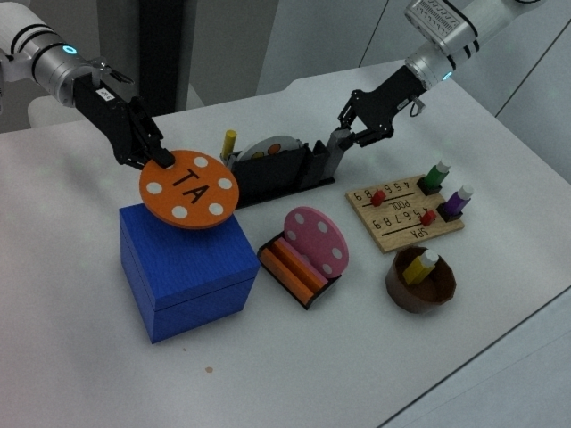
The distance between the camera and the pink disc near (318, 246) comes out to 23.6 inches.
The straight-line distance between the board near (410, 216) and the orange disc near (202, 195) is 15.4 inches.
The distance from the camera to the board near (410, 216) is 29.6 inches.
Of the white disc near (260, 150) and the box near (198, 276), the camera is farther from the white disc.
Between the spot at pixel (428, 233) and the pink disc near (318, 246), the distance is 9.1 inches.
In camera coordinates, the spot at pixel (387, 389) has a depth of 22.5 inches.
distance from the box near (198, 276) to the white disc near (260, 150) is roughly 8.9 inches
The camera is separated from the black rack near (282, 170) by 27.1 inches.
